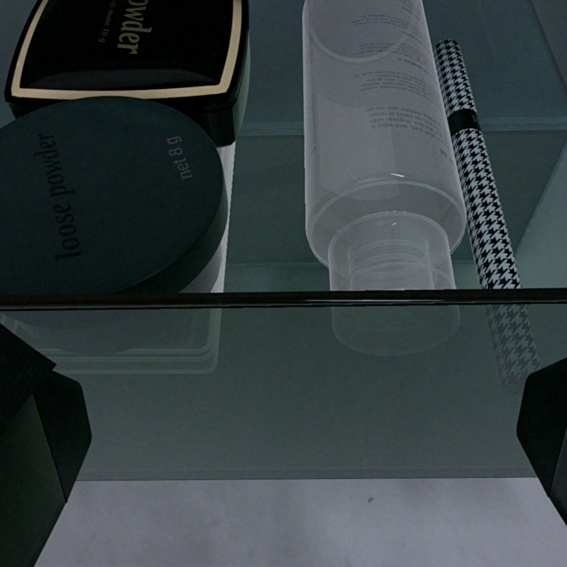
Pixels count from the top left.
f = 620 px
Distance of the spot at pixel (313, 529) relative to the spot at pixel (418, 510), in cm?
3.8 centimeters.
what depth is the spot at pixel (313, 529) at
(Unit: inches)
8.6 inches.
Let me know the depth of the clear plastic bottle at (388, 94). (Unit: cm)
15.4 centimeters.
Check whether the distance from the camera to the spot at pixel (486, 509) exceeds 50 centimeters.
No.
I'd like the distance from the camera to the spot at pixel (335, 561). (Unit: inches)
8.3 inches.
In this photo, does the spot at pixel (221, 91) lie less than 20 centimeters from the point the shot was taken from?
Yes.
